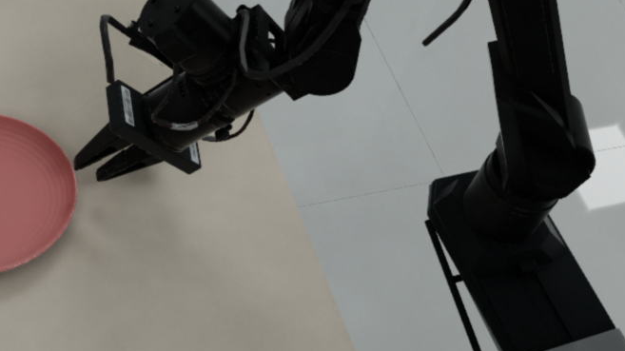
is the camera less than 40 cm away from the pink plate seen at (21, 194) Nope.
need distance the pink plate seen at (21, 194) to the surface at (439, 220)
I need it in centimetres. 41.4
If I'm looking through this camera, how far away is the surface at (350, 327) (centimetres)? 178.4
